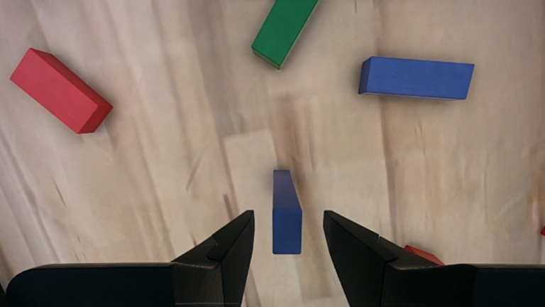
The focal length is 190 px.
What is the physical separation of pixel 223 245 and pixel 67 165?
0.20 metres

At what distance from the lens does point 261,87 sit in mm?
155

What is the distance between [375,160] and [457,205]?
8.8 cm

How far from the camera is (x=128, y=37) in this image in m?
0.15

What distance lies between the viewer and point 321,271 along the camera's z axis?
0.19m

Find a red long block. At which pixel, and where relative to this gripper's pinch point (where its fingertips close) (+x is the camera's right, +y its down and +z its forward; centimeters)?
(45,74), offset (-17.7, -9.6, 3.5)

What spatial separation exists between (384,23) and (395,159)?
0.359 ft

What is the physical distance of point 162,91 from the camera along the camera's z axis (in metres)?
0.16

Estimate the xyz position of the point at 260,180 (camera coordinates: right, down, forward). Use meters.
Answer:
(-0.011, 0.024, 0.169)

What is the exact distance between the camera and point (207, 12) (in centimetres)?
14.5

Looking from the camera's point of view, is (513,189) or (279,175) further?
(513,189)

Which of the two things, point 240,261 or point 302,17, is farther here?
point 302,17

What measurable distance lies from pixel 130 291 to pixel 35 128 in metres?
0.23

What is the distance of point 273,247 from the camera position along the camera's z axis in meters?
0.10

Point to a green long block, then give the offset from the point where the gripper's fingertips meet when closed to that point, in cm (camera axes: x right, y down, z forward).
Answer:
[289, 29], offset (0.3, -12.5, 2.8)

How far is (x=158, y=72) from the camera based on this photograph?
154mm

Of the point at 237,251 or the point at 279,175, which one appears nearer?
the point at 237,251

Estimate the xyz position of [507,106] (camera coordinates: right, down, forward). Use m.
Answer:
(0.194, -0.038, 0.156)

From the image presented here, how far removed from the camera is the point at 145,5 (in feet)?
0.47
